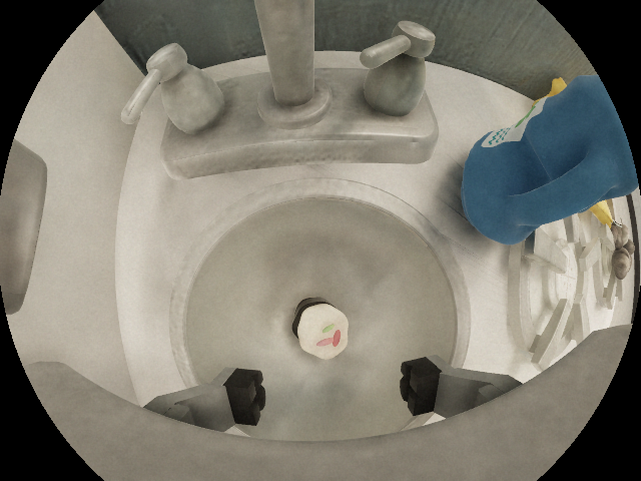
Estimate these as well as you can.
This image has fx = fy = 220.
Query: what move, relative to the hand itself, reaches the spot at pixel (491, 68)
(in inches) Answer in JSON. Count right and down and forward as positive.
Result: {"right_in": 5.5, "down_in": -8.0, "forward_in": 0.6}
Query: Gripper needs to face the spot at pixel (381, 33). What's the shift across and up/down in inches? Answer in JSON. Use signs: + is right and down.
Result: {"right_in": 1.4, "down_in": -7.8}
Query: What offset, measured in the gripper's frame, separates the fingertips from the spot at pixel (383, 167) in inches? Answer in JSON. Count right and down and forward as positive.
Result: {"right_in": 1.0, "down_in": -3.8, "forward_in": 0.8}
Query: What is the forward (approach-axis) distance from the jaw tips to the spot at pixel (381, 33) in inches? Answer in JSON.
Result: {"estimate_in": 0.3}
